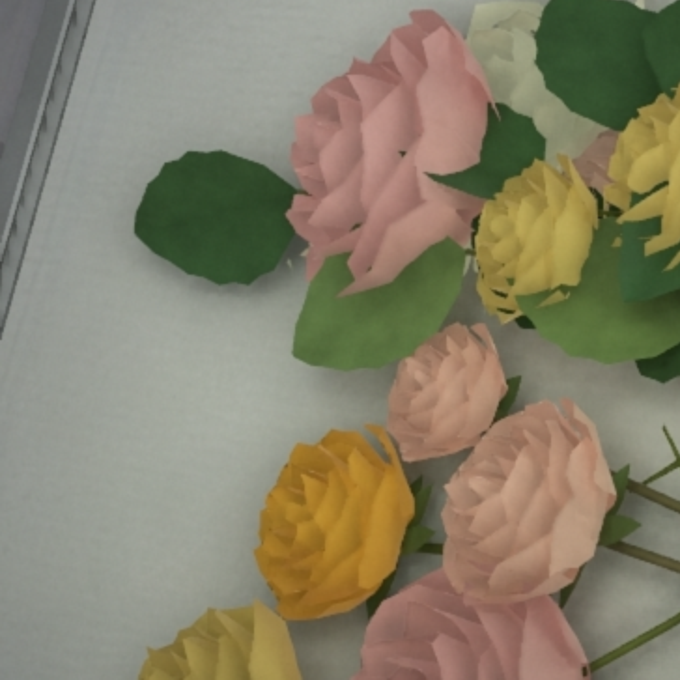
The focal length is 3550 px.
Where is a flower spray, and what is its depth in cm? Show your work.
Location: (430, 120)
Opposite edges: (293, 198), (493, 101)
Apparent span = √((493 - 293)² + (198 - 101)²) = 222 px
Actual span ≈ 6.4 cm
Distance = focal length × actual span / apparent span = 3550 × 6.4 / 222 = 102.3 cm
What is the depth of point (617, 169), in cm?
97.5
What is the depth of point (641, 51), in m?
1.00
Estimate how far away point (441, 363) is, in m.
0.97
